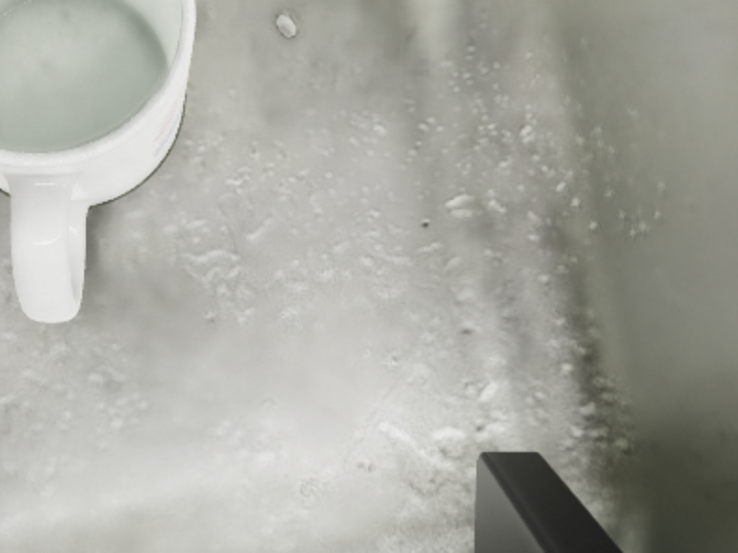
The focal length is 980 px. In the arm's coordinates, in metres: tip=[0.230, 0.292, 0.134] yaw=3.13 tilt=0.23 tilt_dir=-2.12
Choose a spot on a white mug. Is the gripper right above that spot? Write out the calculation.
White mug: at (32, 83)
Going straight down, the gripper lands at: (163, 387)
Offset right in the picture: about -0.037 m
Offset up in the picture: about 0.084 m
Picture right, in the arm's axes = (cos(yaw), sin(yaw)) = (cos(3.13), sin(3.13)) = (-1.000, 0.012)
Picture up, in the arm's axes = (-sin(yaw), cos(yaw)) = (-0.012, -1.000)
Move = offset right * picture right + offset up * picture up = -0.037 * (-1.000, 0.012) + 0.084 * (-0.012, -1.000) = (0.036, -0.084) m
Target = tip + move = (0.230, 0.292) + (0.036, -0.084) = (0.266, 0.208) m
Length of the move = sqrt(0.036^2 + (-0.084)^2) = 0.091 m
Lined up (within 0.02 m)? 0.091 >= 0.02, so no
